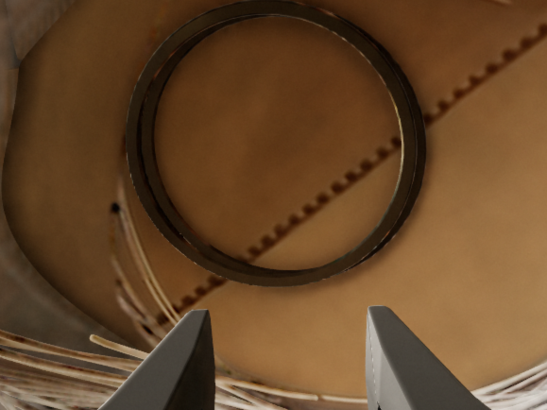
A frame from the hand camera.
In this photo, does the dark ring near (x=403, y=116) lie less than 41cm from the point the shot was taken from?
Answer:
yes
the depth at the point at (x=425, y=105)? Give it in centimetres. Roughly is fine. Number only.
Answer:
23
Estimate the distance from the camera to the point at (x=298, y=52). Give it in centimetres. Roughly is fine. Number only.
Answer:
23
